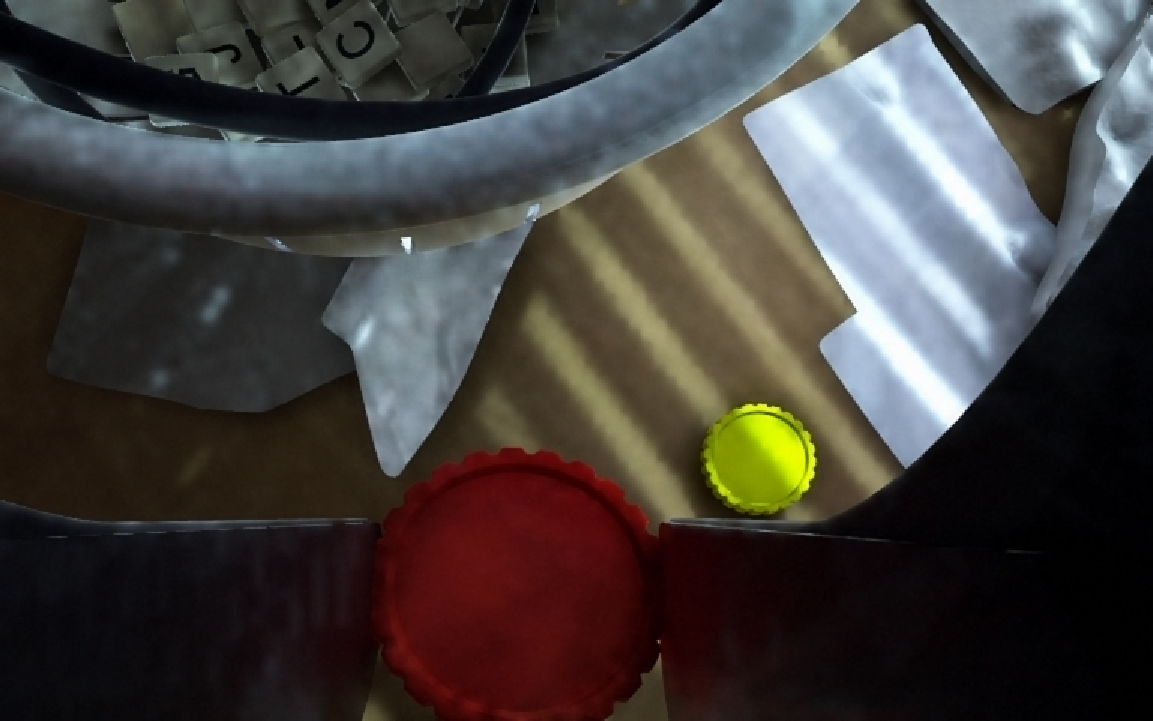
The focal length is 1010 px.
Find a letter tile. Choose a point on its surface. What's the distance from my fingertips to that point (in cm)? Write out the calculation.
Where the fingertips would meet: pixel (517, 554), depth ≈ 11.8 cm
Letter tile: pixel (365, 53), depth ≈ 29.0 cm
Ahead = object depth - fingertip depth = 29.0 - 11.8 = 17.2 cm
Right of the fingertips ≈ -5.3 cm
Down from the fingertips ≈ -11.0 cm
Total distance = √(ahead² + right² + down²) = √(17.2² + (-5.3)² + (-11.0)²) = 21.1 cm
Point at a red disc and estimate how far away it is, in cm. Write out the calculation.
Pixel: (569, 621)
Edges: (372, 584), (662, 584)
Apparent span = 662 - 372 = 290 px
Real span ≈ 3.2 cm
Depth = focal length · real span / apparent span = 1010 · 3.2 / 290 = 11.1 cm
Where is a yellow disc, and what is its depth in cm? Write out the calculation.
Pixel: (746, 439)
Edges: (729, 411), (786, 507)
Apparent span = √((786 - 729)² + (507 - 411)²) = 112 px
Real span ≈ 3.3 cm
Depth = focal length · real span / apparent span = 1010 · 3.3 / 112 = 29.8 cm
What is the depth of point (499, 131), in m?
0.152
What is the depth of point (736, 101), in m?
0.162
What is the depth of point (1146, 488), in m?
0.024
